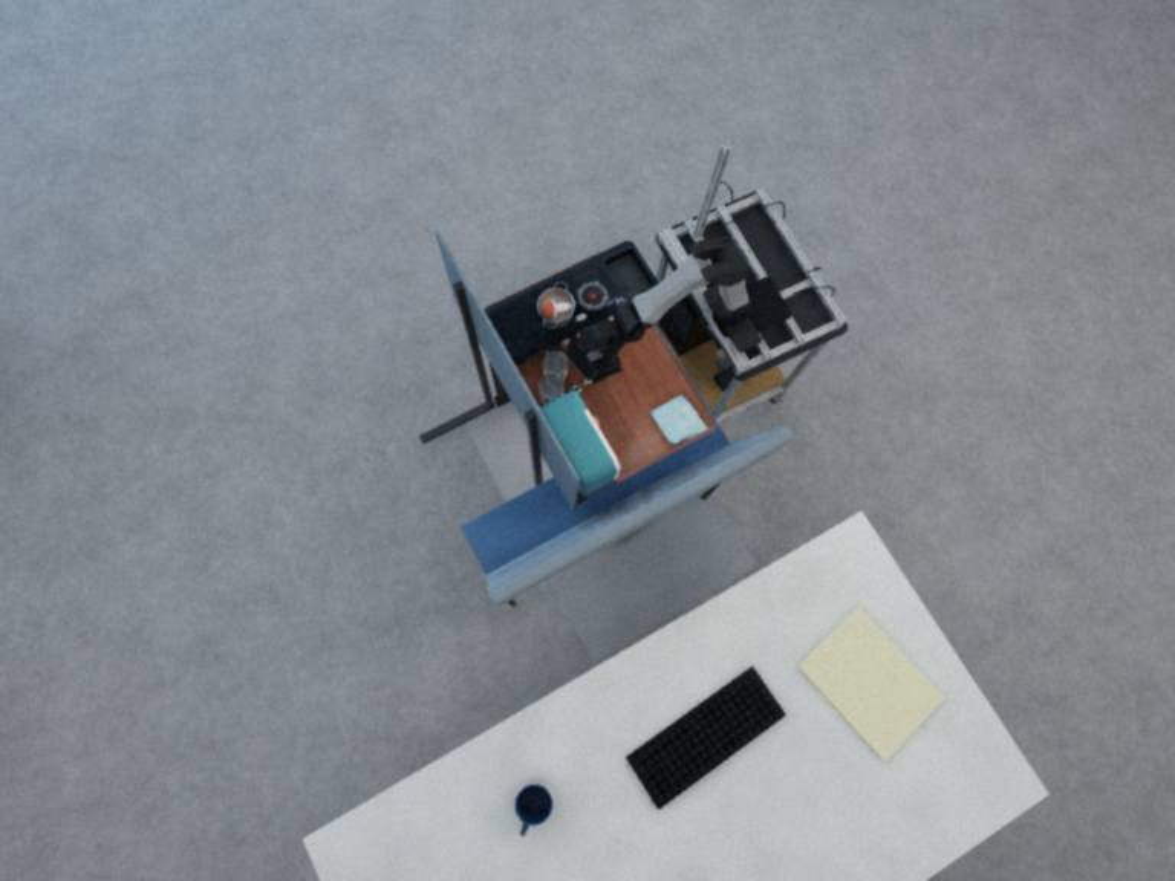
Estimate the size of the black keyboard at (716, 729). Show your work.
Actual size ≈ 35.6 cm
Opposite edges: (642, 783), (769, 691)
Size in pixels = √((769 − 642)² + (783 − 691)²) = 157 px
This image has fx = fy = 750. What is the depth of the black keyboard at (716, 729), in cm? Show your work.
Depth = focal length × actual size ÷ size in pixels = 750 × 35.6 ÷ 157 = 170.1 cm
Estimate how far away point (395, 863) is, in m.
1.633
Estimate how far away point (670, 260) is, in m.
2.137
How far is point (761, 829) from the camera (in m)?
1.678
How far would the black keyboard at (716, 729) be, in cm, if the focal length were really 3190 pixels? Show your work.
Depth = focal length × actual size ÷ size in pixels = 3190 × 35.6 ÷ 157 = 723.3 cm
